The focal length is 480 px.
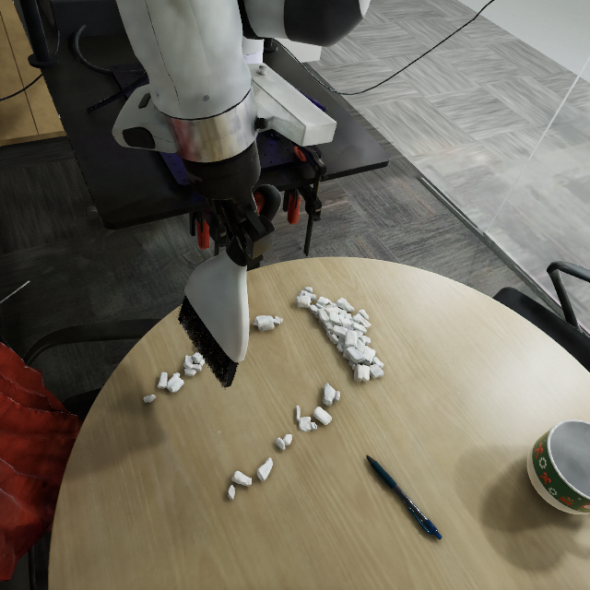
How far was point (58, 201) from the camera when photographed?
200.9cm

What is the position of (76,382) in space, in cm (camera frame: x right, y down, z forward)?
(-68.9, 27.4, 151.3)

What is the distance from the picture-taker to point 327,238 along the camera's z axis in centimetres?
208.2

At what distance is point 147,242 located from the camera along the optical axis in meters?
1.927

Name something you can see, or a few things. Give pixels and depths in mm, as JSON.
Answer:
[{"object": "chair", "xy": [88, 330], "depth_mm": 915}, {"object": "blue pen", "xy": [413, 510], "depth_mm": 674}]

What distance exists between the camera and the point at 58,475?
71.0cm

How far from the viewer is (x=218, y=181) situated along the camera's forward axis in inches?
17.92

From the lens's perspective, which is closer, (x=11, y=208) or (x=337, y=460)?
(x=337, y=460)

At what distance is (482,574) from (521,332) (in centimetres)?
45.0

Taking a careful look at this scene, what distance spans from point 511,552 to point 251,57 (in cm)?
88.2

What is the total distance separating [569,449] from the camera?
0.751m

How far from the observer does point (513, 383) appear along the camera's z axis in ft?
2.768

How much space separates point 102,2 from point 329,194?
4.263ft

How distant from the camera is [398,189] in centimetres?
237.0

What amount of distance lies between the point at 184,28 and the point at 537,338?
0.838 meters

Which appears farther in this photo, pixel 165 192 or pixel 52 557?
pixel 165 192

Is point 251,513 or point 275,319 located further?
point 275,319

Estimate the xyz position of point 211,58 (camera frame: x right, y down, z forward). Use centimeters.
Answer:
(-6.1, -17.4, 35.4)
